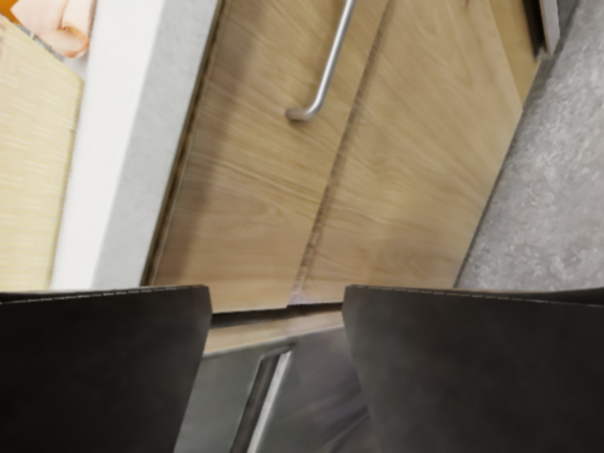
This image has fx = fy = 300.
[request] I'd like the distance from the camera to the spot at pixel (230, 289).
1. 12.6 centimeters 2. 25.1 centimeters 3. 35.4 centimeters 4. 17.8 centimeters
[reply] 2
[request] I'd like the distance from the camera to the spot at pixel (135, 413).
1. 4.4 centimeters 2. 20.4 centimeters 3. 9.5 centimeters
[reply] 1
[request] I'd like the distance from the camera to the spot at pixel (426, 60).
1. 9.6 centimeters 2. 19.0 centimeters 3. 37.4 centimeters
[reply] 3
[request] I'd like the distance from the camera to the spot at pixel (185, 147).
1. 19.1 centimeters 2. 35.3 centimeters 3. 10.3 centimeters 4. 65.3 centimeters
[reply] 1
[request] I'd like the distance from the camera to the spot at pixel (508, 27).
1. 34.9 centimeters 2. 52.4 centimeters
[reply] 2
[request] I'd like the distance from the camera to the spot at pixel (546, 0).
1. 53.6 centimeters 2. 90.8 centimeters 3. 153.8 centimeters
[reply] 1
